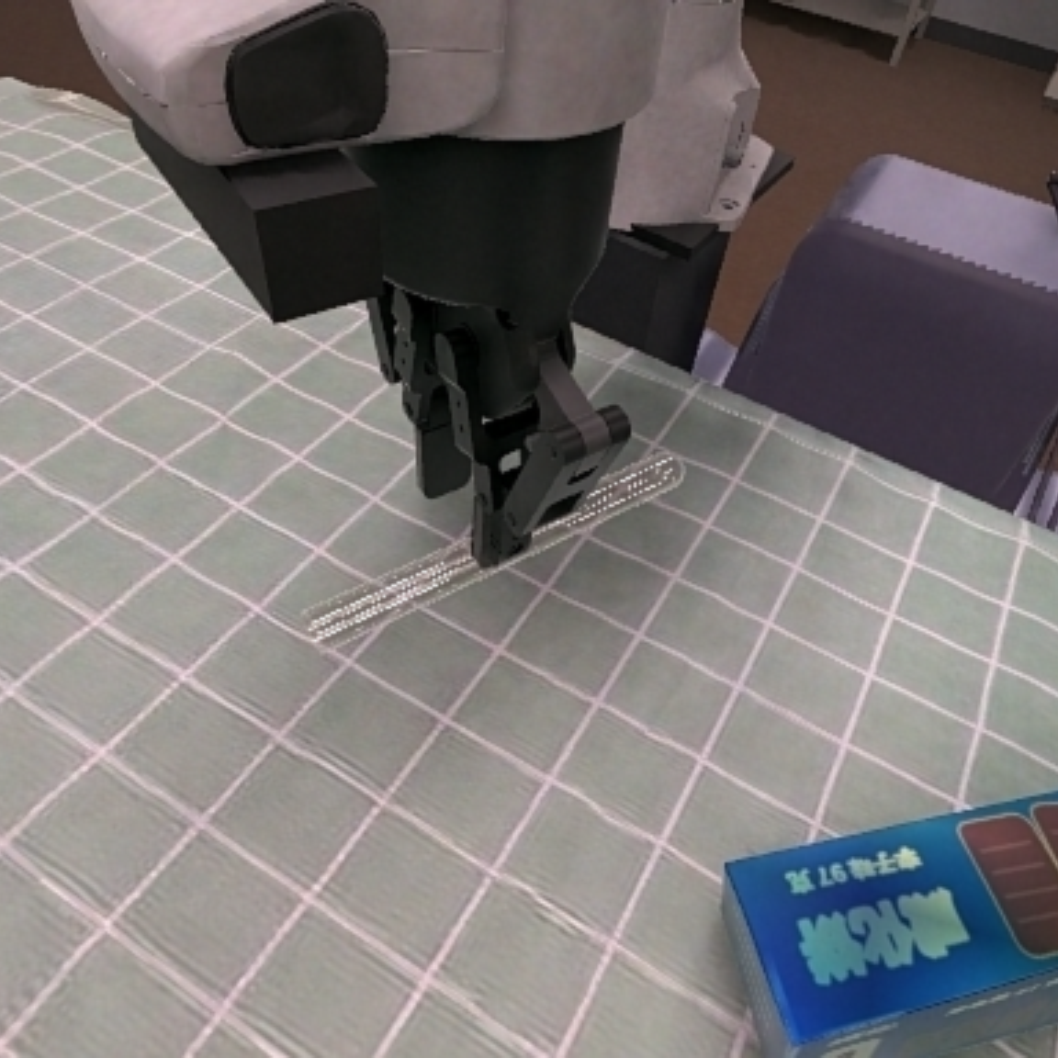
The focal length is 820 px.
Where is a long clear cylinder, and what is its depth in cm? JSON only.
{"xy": [398, 599], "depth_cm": 33.4}
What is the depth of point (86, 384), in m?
0.42
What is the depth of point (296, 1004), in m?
0.25
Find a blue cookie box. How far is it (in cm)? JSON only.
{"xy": [1056, 940], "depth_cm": 24.2}
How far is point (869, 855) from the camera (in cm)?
25.8
